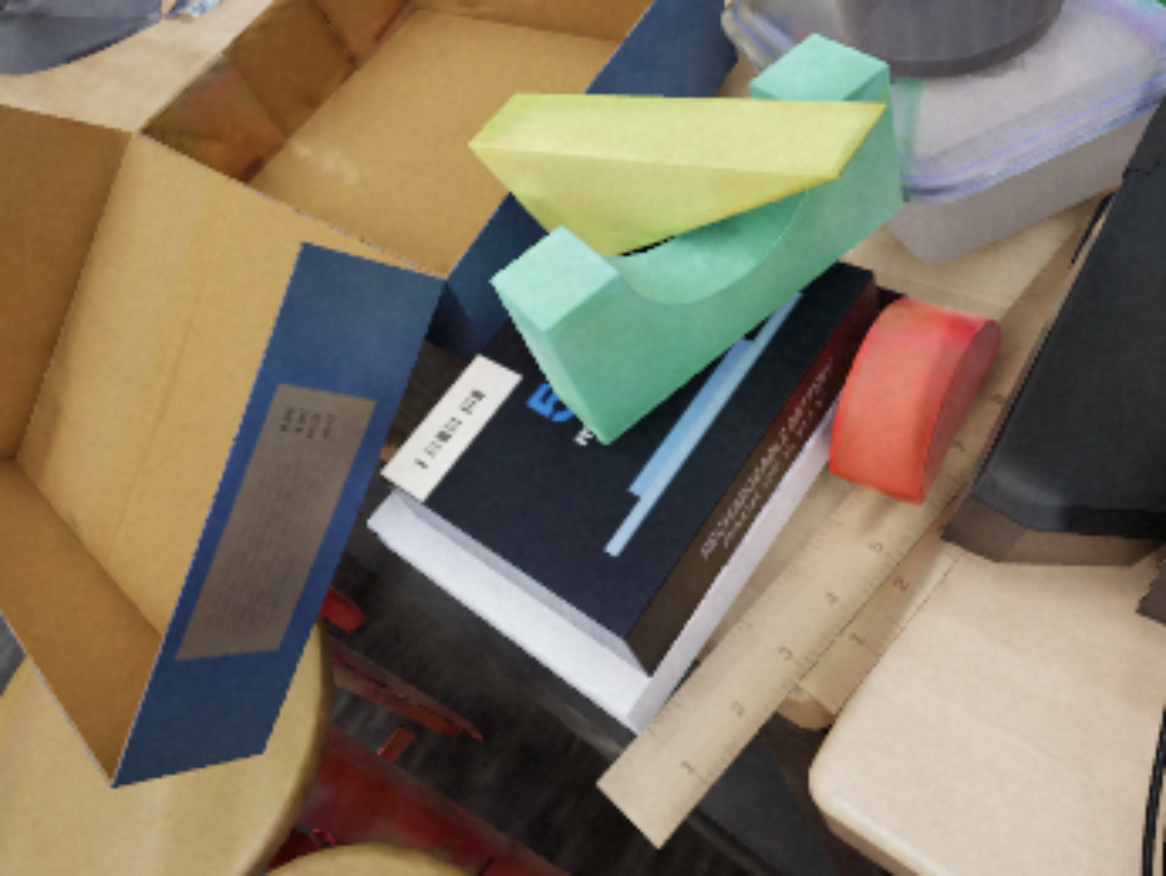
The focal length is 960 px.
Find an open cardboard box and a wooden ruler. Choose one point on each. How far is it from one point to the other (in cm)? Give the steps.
Open cardboard box: pixel (193, 449), depth ~ 50.2 cm
Wooden ruler: pixel (790, 631), depth ~ 33.8 cm
Offset across the image ~ 26.5 cm
Depth offset = 50.2 - 33.8 = 16.4 cm
Distance = sqrt(offset across the image**2 + depth offset**2) = sqrt(26.5**2 + 16.4**2) = 31.2 cm
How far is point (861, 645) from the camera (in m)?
0.33
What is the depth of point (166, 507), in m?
0.51
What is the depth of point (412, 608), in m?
1.56
